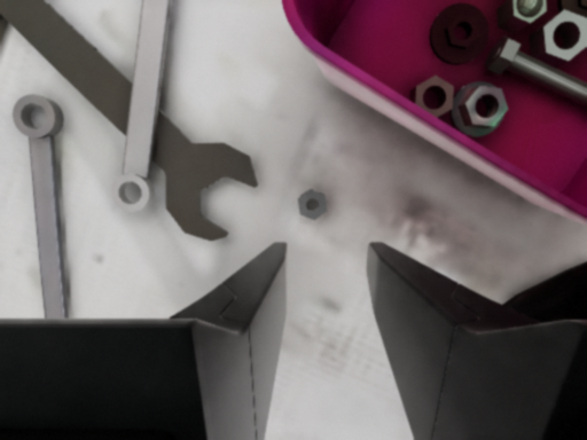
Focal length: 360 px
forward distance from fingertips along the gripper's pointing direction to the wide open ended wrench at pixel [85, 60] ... 6 cm
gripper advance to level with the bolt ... 6 cm
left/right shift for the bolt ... Right: 8 cm
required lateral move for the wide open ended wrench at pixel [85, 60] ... Left
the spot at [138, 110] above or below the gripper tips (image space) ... Above
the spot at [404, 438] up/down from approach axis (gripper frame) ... Down: 11 cm
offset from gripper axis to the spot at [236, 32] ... Left: 4 cm and up: 7 cm
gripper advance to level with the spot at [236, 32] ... 7 cm
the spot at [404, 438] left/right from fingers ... Right: 4 cm
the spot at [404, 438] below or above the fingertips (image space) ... Below
